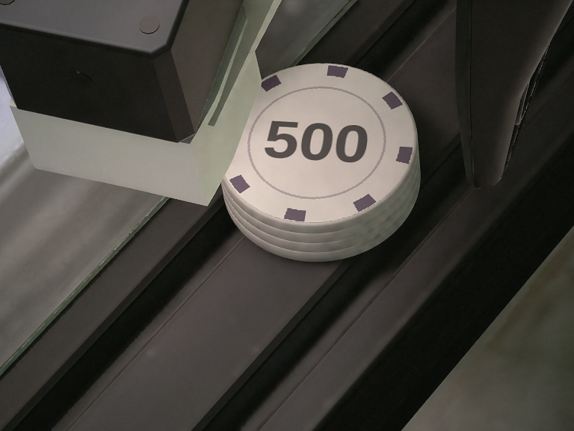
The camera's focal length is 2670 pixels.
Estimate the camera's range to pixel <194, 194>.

412 mm or so.

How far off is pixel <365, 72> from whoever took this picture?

Its depth is about 537 mm.

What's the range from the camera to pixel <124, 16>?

Pixel <124, 16> sits about 380 mm away.

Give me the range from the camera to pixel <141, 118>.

Depth: 394 mm.

